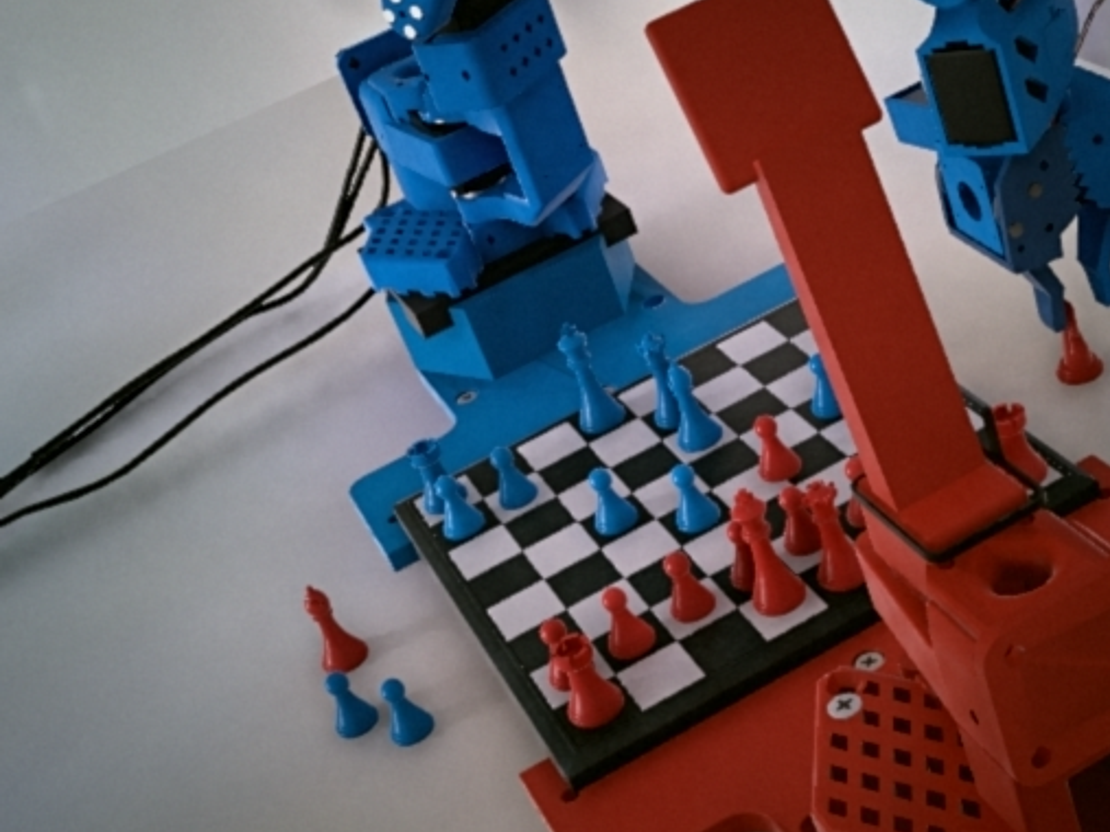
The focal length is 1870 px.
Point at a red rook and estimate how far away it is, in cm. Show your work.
Location: (590, 712)
Edge pixels: (572, 635), (602, 724)
Size in the image = √((602 - 572)² + (724 - 635)²) = 94 px
Physical size ≈ 2.8 cm
Distance from the camera = focal length · physical size / size in the image = 1870 · 2.8 / 94 = 55.7 cm
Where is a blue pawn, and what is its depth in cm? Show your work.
Location: (357, 717)
Edge pixels: (324, 685), (367, 731)
Size in the image = √((367 - 324)² + (731 - 685)²) = 63 px
Physical size ≈ 2.1 cm
Distance from the camera = focal length · physical size / size in the image = 1870 · 2.1 / 63 = 62.3 cm
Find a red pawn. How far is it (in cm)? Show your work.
Location: (625, 625)
Edge pixels: (623, 589), (634, 656)
Size in the image = √((634 - 623)² + (656 - 589)²) = 68 px
Physical size ≈ 2.2 cm
Distance from the camera = focal length · physical size / size in the image = 1870 · 2.2 / 68 = 60.5 cm
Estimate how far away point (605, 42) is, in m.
1.087
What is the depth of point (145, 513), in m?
0.785
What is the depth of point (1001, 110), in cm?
57.5
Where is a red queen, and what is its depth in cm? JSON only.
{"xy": [848, 570], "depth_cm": 57.1}
